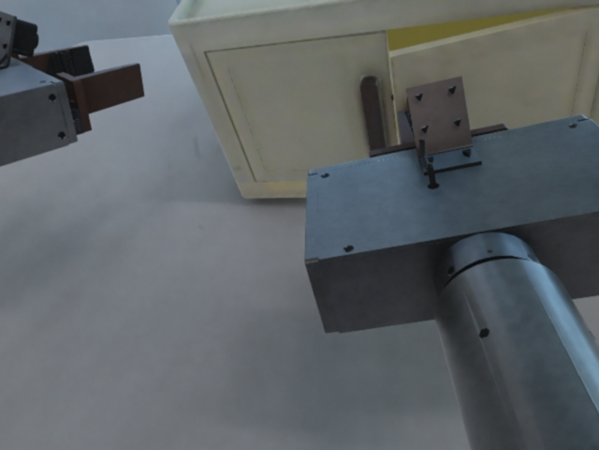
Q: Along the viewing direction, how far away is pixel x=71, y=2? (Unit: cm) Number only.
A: 91.9
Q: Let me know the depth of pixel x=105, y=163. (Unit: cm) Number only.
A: 60.7
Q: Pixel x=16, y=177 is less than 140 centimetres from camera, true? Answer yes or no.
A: yes
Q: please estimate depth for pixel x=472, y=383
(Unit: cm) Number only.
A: 16.0
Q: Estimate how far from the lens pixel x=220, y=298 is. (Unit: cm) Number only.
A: 43.4
